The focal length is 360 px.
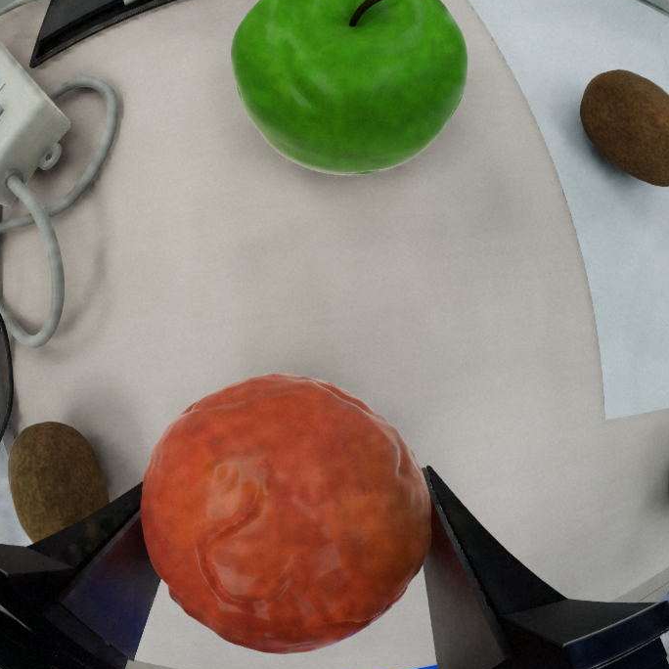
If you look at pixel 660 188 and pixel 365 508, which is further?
pixel 660 188

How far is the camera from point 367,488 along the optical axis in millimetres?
63

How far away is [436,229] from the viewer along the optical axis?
14.7cm

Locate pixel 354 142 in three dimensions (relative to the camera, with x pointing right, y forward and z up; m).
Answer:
(0.006, 0.091, 0.054)

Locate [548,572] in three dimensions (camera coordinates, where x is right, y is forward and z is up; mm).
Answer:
(132, 160, -146)

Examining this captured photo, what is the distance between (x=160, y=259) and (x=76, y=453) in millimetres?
97

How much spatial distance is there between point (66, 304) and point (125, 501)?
0.126m

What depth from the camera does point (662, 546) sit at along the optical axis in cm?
16.1

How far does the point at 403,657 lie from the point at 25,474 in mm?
240

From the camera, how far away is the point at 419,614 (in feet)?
0.529

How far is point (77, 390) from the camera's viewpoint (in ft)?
0.501

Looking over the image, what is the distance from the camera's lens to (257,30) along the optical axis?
0.076 meters

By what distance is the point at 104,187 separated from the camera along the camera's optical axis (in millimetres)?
145

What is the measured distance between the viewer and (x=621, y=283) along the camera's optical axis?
0.147 meters

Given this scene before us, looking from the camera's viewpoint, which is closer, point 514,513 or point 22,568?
point 22,568

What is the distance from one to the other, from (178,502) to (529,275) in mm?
160

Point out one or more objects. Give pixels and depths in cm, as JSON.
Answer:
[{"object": "orange-red fruit", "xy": [277, 523], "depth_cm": 5.5}, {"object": "white power strip", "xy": [2, 128], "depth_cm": 9.9}, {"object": "green apple", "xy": [385, 38], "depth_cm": 7.3}, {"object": "brown kiwi", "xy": [623, 99], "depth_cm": 9.9}]

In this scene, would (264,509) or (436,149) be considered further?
(436,149)
